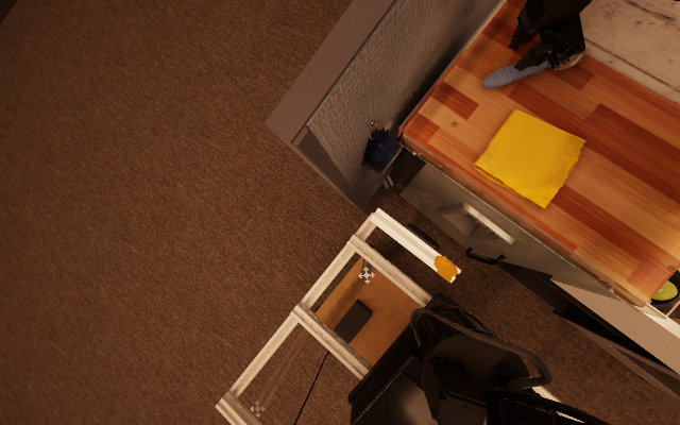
Prompt: For this image, determine the depth of the yellow cloth @ 526,143. In millimetres, please. Number only.
Response: 316

Prompt: How far is the blue bag @ 379,164 to the yellow cloth @ 526,143? In millimetres, please. Number only.
Response: 205

Prompt: Figure out the depth difference between point 123,1 and the closer blue bag @ 379,164
In millimetres, please. Number only.
Response: 736

Prompt: Which of point 130,338 and point 444,341 is at the greater distance from the camera?
Response: point 130,338

